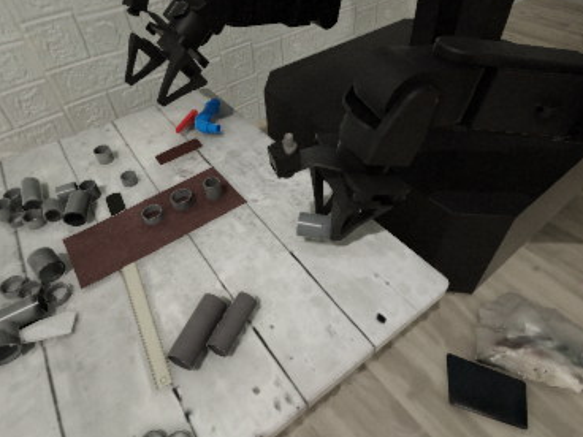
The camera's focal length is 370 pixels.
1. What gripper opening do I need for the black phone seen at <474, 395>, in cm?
7.6
